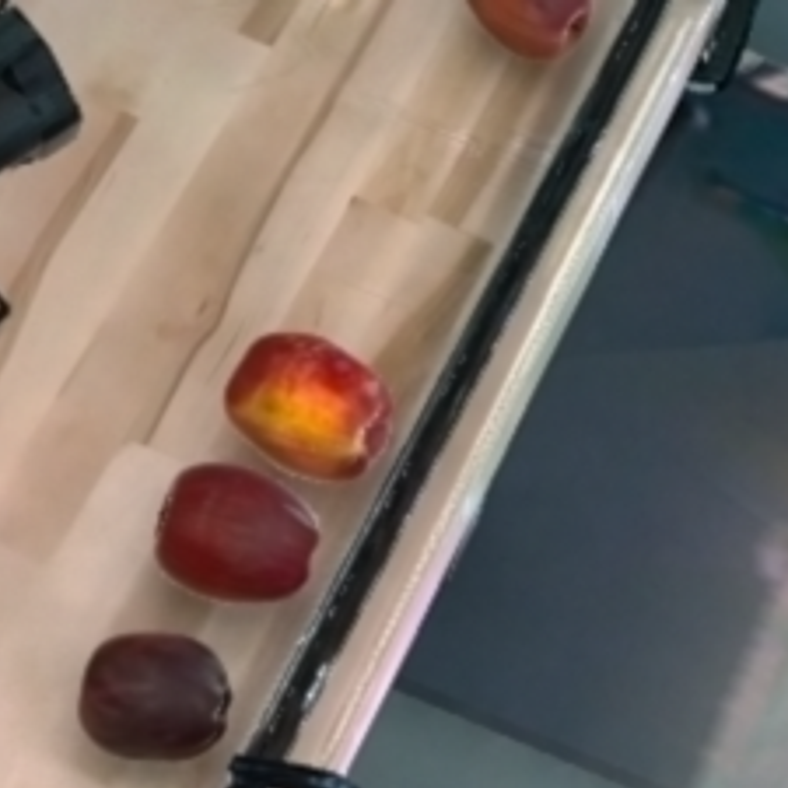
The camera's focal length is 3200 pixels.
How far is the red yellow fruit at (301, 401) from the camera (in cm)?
171.3
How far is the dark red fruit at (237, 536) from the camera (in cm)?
168.9
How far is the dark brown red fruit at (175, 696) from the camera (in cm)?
164.1
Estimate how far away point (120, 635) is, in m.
1.616
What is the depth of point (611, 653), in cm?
279.0
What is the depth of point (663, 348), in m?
2.999
